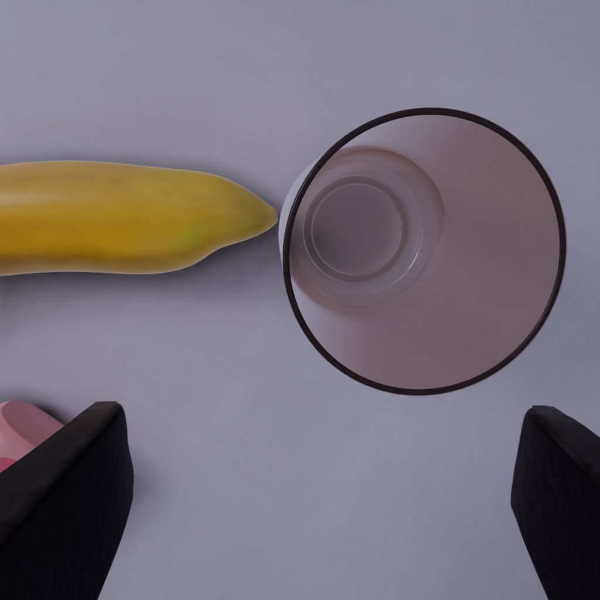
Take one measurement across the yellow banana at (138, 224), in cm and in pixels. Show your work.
Real size ≈ 3.7 cm
Edge pixels: (137, 165), (139, 274)
Size in the image = sqrt((139 - 137)^2 + (274 - 165)^2) = 109 px
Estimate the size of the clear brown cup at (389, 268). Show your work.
Real size ≈ 7.8 cm
Edge pixels: (295, 316), (554, 186)
Size in the image = sqrt((554 - 295)^2 + (316 - 186)^2) = 290 px
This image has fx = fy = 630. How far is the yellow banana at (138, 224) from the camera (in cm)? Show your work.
Distance = focal length * real size / size in the image = 630 * 3.7 / 109 = 21.4 cm
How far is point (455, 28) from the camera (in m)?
0.238
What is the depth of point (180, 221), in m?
0.204
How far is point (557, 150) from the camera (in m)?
0.249
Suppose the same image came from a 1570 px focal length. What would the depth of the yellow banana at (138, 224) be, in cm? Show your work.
Distance = focal length * real size / size in the image = 1570 * 3.7 / 109 = 53.3 cm
